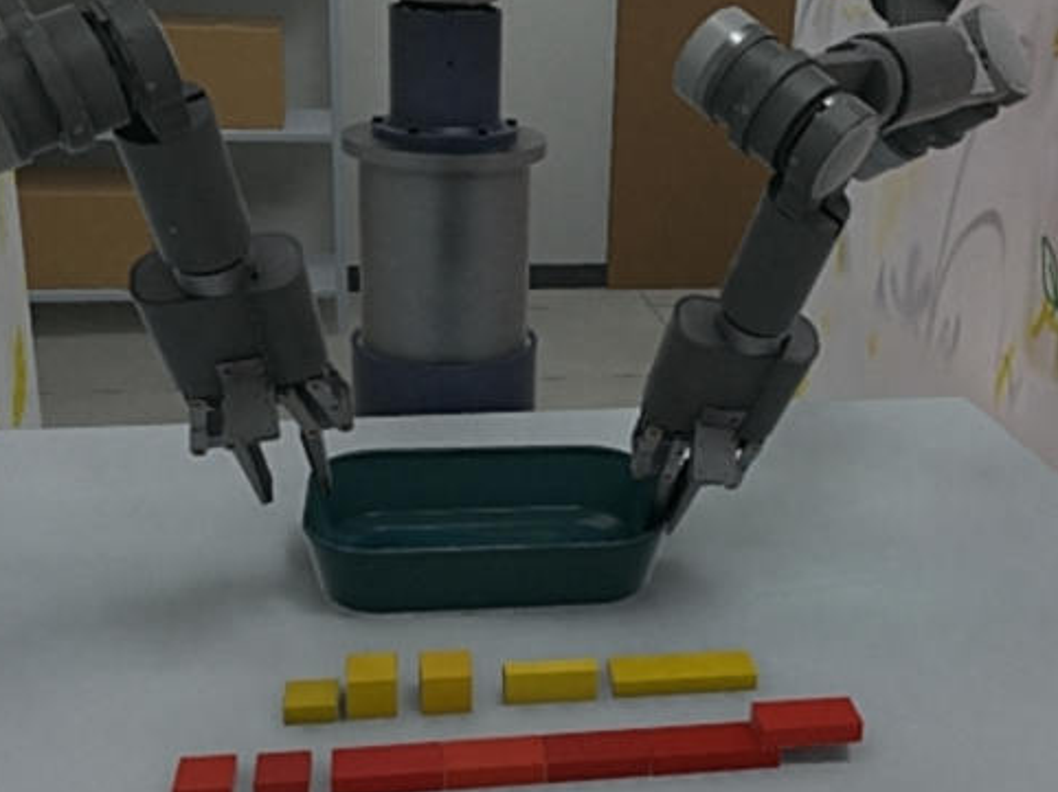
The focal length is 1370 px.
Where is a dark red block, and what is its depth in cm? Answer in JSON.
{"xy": [613, 762], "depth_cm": 74.9}
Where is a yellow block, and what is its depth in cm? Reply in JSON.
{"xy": [576, 683], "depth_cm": 81.6}
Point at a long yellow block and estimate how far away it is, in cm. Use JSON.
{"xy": [699, 670], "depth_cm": 83.9}
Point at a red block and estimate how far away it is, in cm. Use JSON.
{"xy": [462, 771], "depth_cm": 73.2}
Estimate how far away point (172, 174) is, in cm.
65.4
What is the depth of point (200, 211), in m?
0.68
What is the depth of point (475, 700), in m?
0.82
